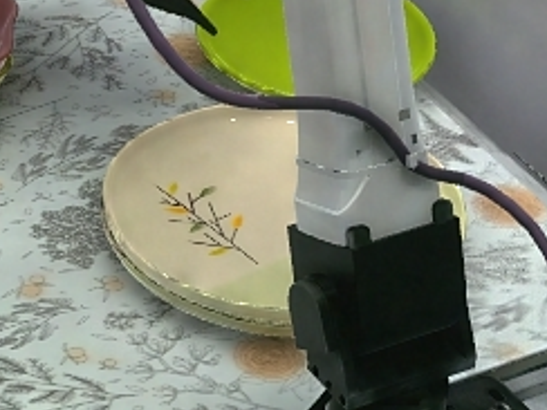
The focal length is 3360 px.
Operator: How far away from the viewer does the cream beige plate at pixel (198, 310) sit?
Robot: Maybe 6.2 feet.
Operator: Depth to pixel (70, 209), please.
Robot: The camera is 6.5 feet from pixel (70, 209).
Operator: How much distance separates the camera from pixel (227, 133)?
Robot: I'd estimate 6.6 feet.
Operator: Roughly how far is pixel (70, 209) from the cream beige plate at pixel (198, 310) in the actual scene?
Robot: 0.4 feet
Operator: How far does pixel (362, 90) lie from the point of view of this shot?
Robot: About 5.5 feet.
